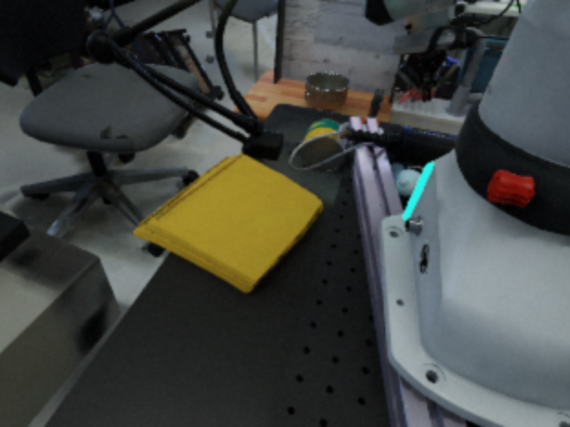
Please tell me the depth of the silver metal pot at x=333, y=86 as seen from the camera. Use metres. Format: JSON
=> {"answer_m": 1.030}
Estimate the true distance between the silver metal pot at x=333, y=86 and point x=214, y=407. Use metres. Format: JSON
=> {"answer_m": 0.912}
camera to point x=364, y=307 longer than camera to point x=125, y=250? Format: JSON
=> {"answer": false}
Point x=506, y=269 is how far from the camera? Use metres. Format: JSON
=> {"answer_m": 0.245}
